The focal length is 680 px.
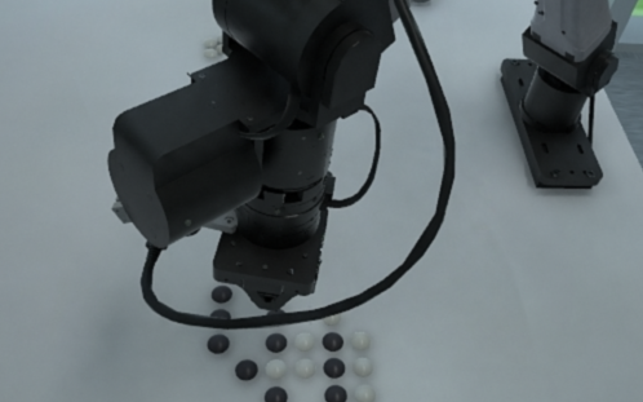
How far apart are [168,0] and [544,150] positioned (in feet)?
1.689

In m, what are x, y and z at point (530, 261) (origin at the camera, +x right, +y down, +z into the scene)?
(0.205, 0.059, 0.663)

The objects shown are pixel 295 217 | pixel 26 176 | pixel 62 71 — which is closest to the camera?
pixel 295 217

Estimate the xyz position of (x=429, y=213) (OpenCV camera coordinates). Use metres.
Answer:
(0.110, 0.013, 0.693)

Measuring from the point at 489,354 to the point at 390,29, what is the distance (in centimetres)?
34.7

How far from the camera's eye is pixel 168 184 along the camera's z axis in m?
0.335

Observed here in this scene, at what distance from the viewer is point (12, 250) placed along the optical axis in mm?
634

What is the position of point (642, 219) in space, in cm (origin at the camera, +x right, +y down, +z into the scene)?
(34.1, 1.9, 70.9)

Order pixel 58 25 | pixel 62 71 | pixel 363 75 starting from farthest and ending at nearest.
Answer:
pixel 58 25 → pixel 62 71 → pixel 363 75

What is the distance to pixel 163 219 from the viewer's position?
34.0cm

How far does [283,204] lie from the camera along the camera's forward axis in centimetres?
41.5

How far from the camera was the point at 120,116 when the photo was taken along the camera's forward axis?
0.334m

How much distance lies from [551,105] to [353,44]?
1.529 feet

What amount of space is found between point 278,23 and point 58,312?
384 millimetres

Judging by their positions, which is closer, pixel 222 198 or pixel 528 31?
pixel 222 198

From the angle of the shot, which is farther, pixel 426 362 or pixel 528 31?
pixel 528 31

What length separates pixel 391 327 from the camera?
607mm

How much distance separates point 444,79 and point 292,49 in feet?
1.795

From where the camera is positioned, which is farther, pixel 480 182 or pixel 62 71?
pixel 62 71

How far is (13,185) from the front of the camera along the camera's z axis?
0.681 m

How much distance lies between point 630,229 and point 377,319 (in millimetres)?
296

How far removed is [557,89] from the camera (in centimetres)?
70.4

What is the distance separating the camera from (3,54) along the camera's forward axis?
80.2cm
